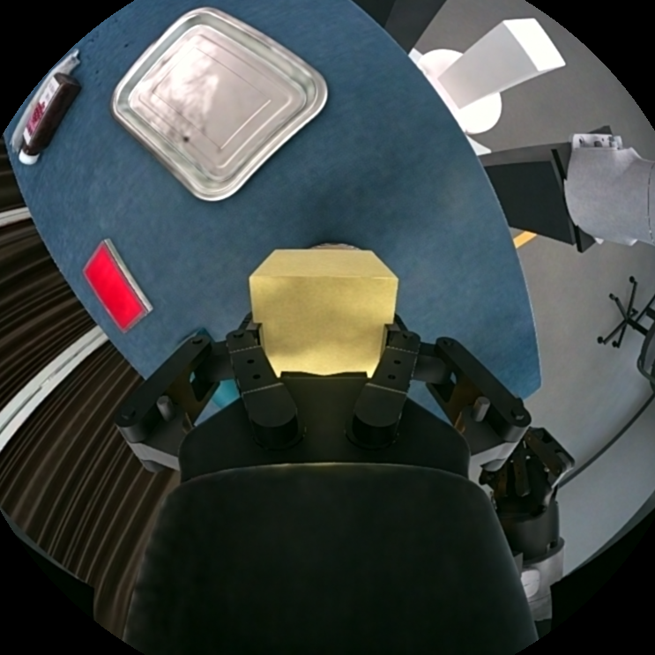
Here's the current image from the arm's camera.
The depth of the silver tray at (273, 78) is 18.6 cm.
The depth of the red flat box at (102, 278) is 26.9 cm.
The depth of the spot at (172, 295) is 30.2 cm.
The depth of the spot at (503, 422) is 6.5 cm.
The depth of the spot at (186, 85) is 17.7 cm.
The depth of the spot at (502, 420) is 6.6 cm.
